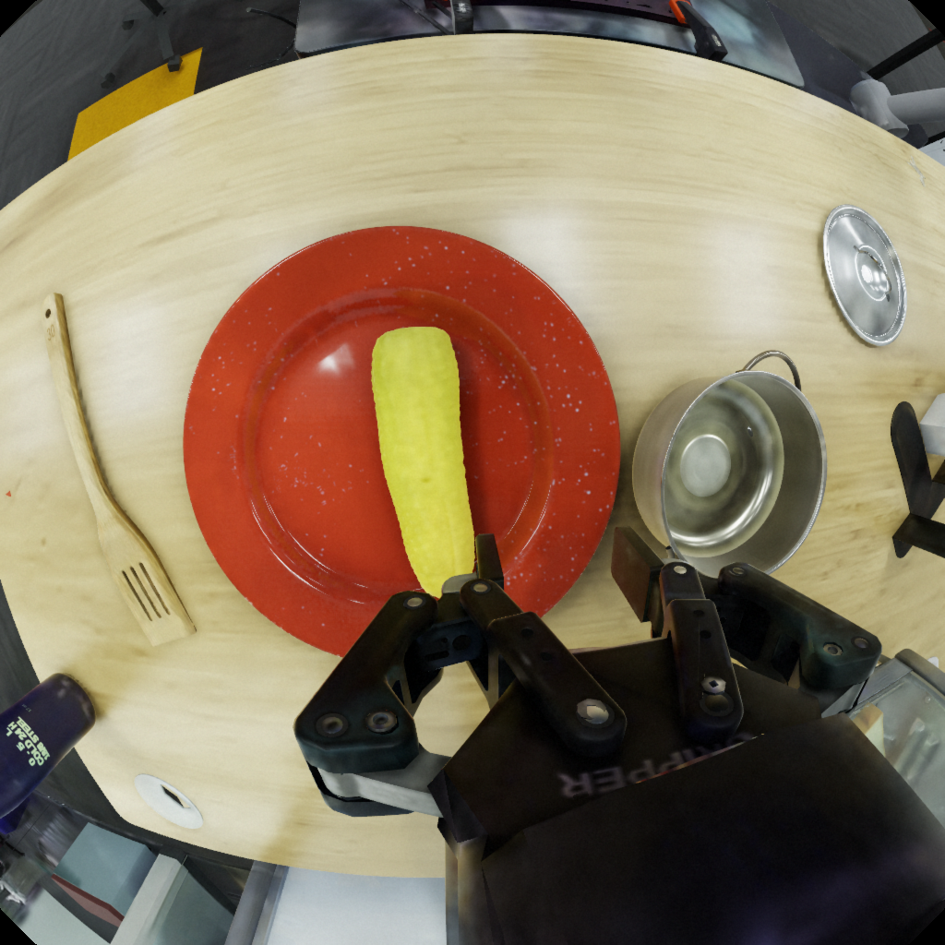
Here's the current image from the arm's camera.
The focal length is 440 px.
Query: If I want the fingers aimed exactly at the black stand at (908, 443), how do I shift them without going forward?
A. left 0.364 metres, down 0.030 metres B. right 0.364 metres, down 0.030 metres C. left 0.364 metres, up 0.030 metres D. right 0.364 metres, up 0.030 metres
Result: D. right 0.364 metres, up 0.030 metres
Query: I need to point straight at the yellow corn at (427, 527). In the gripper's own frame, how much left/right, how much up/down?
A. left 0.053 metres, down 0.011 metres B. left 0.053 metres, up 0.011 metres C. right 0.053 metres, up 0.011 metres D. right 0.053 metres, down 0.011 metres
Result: A. left 0.053 metres, down 0.011 metres
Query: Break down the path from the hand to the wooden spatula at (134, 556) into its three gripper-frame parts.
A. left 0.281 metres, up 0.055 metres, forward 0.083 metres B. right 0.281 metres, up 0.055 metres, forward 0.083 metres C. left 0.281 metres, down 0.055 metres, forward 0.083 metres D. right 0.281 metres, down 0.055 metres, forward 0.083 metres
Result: C. left 0.281 metres, down 0.055 metres, forward 0.083 metres
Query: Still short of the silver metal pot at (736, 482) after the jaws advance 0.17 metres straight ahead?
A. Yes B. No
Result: B. No
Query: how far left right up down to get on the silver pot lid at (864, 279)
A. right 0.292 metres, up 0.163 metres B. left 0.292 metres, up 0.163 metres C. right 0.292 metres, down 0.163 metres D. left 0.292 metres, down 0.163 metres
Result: A. right 0.292 metres, up 0.163 metres
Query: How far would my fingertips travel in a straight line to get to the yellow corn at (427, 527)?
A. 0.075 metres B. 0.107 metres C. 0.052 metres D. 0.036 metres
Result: A. 0.075 metres
